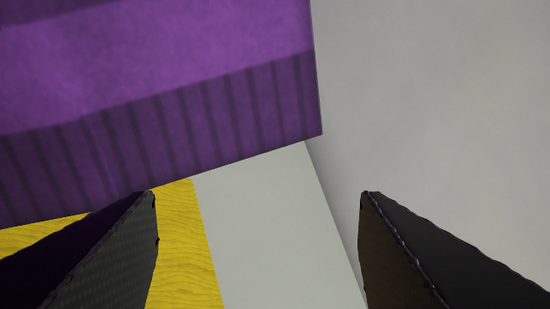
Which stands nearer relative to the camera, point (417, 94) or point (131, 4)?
point (131, 4)

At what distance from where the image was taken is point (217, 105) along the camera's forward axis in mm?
190

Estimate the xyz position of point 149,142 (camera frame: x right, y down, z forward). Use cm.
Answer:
(-3.6, -0.4, 18.9)

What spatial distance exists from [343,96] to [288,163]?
0.114 metres

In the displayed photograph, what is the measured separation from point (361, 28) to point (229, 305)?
40.6cm

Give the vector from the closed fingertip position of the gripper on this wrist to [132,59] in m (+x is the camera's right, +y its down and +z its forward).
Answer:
(-0.035, -0.036, 0.058)

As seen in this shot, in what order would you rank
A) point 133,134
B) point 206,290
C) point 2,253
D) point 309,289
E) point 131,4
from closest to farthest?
point 131,4 < point 133,134 < point 2,253 < point 206,290 < point 309,289

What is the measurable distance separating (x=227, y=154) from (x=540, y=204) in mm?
501

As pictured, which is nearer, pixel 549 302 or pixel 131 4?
pixel 549 302

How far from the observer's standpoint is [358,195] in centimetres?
80.1

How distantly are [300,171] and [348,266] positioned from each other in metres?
0.137

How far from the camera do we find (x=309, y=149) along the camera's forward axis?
2.894 ft

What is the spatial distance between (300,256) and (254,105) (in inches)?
21.96

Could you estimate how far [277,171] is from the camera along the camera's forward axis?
0.805 metres

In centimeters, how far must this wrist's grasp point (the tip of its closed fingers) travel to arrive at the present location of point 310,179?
72.4

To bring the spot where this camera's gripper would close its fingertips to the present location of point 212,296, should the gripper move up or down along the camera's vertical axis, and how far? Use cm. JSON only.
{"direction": "down", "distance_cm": 9.4}

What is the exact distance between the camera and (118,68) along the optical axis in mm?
173

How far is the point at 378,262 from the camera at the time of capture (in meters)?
0.098

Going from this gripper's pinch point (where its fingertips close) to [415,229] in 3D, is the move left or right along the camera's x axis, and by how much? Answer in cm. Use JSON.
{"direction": "right", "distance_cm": 2.2}

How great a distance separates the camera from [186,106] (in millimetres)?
187

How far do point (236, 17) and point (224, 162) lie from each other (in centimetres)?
4.7

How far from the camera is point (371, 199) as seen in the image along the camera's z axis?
4.07 inches

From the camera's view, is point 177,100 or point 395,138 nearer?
point 177,100

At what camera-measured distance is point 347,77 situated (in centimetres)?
84.9

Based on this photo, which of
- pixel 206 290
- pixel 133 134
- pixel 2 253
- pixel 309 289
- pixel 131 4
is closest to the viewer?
pixel 131 4

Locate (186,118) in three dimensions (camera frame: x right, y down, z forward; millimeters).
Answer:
(-26, -10, 189)

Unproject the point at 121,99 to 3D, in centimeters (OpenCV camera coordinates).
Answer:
(-4.2, -1.5, 17.9)
